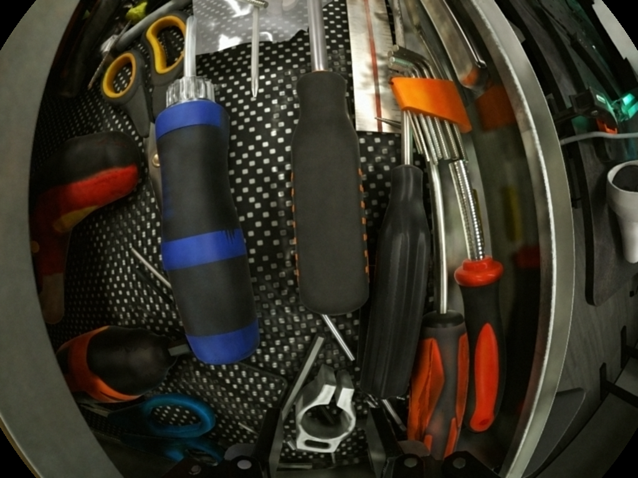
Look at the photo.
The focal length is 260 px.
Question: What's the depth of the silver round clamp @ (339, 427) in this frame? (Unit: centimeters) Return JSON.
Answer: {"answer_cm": 11.3}

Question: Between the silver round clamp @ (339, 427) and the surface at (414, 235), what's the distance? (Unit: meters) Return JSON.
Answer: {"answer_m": 0.109}

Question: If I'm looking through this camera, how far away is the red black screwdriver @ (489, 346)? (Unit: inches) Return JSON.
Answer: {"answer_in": 3.9}

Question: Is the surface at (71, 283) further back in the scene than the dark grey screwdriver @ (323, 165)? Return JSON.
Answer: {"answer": true}

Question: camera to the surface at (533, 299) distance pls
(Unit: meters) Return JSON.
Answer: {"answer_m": 0.090}

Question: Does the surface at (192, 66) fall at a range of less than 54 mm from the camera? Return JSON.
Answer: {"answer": false}

